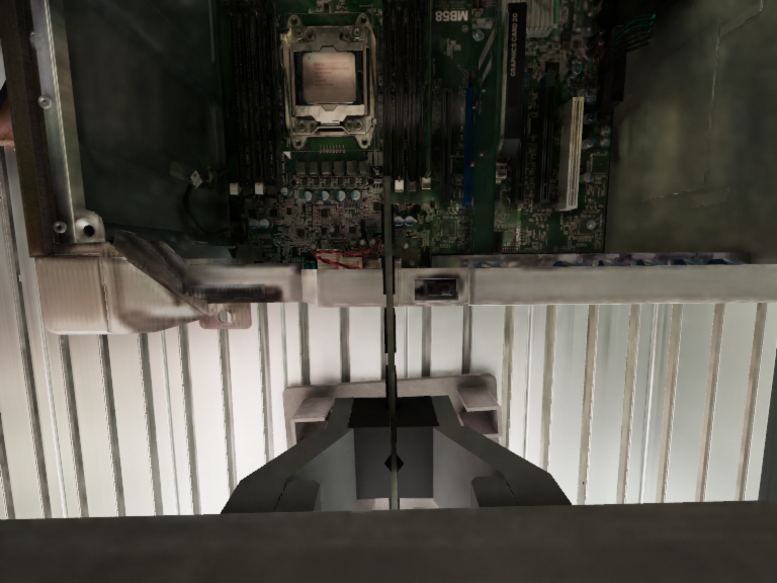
**Question:** Sideways distance, fingertips to the cpu (inches)? Just the number. Use signs: + is right.
**Answer:** -1.9

**Question:** how far away is the cpu from the camera in this shot
I need it in inches. Just the number.
**Answer:** 10.2

**Question:** For the graphics card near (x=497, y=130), what's the left/right correction for the gripper (inches)? Just the number. Count right as positive.
**Answer:** 2.7

